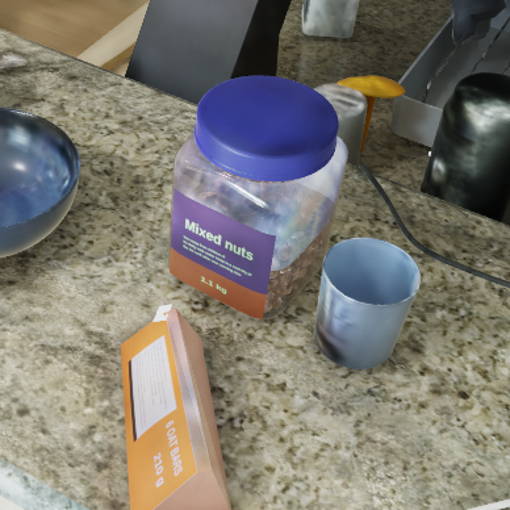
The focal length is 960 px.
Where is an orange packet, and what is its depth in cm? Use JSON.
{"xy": [178, 402], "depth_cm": 72.1}
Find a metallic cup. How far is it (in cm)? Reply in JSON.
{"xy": [362, 339], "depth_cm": 77.5}
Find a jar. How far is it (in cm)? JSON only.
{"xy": [260, 259], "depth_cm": 78.6}
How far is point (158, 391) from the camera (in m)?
0.741
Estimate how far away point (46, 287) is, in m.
0.861
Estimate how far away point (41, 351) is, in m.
0.807
